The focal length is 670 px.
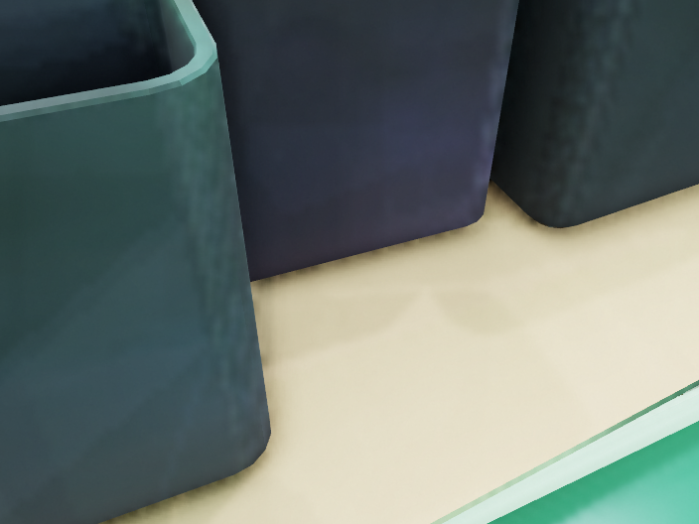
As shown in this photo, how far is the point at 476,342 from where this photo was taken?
0.097 m

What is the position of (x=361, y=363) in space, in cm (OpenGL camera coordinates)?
(0.2, -1.4, -9.5)

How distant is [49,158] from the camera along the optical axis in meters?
0.046

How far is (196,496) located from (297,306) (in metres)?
0.032

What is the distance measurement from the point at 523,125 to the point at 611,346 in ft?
0.123

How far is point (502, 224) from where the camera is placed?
0.381 ft

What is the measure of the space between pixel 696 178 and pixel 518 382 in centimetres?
5.8

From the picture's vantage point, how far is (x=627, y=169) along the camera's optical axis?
10.9cm

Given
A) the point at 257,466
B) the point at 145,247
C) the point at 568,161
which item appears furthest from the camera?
the point at 568,161

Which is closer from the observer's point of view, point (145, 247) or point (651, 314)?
point (145, 247)

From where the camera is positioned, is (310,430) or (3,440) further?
(310,430)

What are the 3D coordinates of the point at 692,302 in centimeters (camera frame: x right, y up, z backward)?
(5.3, -0.6, -10.3)

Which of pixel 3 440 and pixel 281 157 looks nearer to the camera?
pixel 3 440

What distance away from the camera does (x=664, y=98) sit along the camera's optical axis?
0.333 ft

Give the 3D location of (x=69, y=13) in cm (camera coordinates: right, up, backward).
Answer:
(-2.8, 2.5, -6.8)

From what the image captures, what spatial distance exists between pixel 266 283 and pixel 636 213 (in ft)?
0.217

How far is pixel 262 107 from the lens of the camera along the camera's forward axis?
0.278ft

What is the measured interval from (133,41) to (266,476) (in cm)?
5.2

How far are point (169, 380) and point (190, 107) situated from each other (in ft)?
0.095

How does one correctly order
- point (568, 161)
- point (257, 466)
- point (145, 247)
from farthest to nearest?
1. point (568, 161)
2. point (257, 466)
3. point (145, 247)

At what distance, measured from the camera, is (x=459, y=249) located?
0.366ft

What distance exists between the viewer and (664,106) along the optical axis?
103 mm

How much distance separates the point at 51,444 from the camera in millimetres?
65
